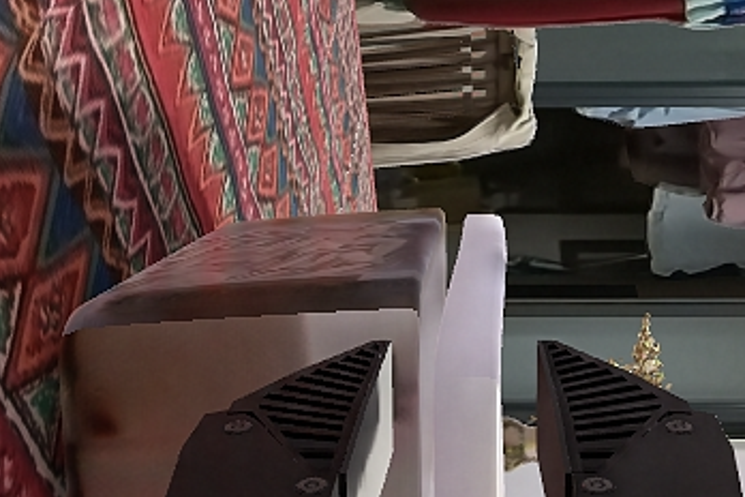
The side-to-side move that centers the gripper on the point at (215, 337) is 6.8 centimeters to the left.
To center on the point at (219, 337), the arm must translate left.
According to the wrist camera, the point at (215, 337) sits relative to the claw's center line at 0.4 centimeters up.
